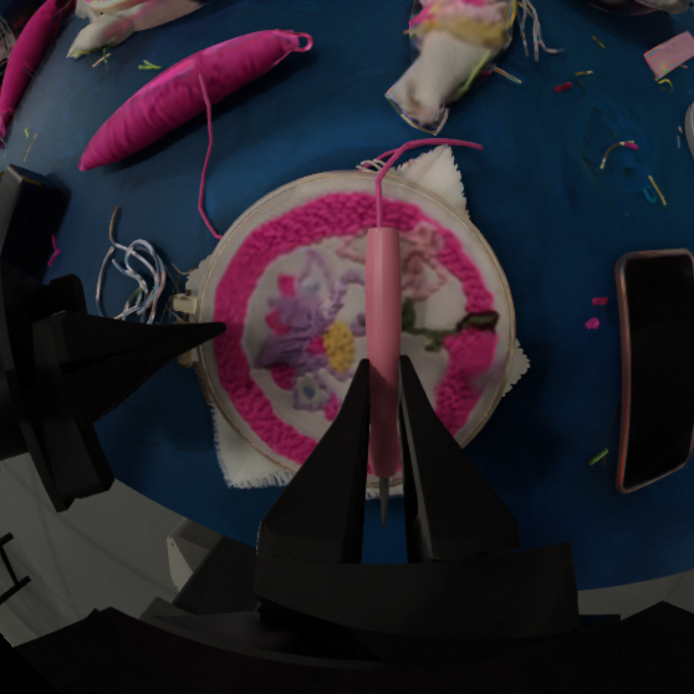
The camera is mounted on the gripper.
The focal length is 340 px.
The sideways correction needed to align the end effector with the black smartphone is 0.169 metres to the right.
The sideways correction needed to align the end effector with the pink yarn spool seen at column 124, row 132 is 0.159 metres to the left.
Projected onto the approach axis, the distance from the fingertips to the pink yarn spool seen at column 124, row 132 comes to 0.107 metres.
